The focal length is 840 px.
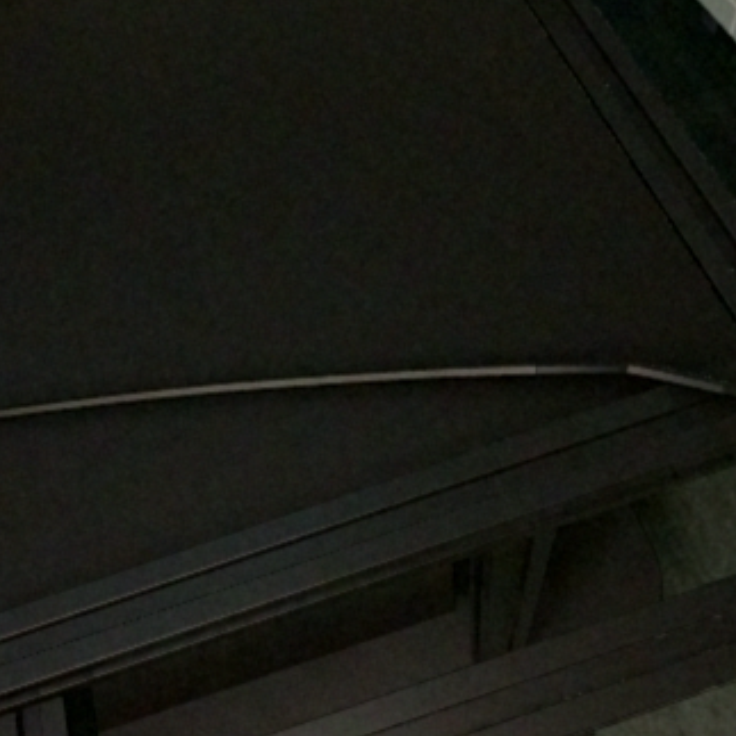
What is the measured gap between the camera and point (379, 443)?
347 millimetres

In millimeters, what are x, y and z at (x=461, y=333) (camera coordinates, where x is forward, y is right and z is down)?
(368, 40, -15)

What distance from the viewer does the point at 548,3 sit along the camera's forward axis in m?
0.469

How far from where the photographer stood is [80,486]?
352mm

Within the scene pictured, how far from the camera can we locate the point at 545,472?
313 mm

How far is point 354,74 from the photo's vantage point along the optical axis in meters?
0.452

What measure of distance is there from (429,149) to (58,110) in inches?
8.39

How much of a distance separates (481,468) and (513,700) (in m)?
0.081

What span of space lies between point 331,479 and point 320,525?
36 mm

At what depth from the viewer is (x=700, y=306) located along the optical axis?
0.361 m

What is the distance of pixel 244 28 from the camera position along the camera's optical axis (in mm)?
481

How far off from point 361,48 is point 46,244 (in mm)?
199

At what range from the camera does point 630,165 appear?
401 millimetres

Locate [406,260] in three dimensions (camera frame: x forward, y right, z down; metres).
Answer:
(0.390, 0.018, -0.049)

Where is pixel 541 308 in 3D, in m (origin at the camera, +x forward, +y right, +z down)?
(0.369, 0.075, -0.026)

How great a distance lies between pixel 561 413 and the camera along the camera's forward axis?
344 millimetres
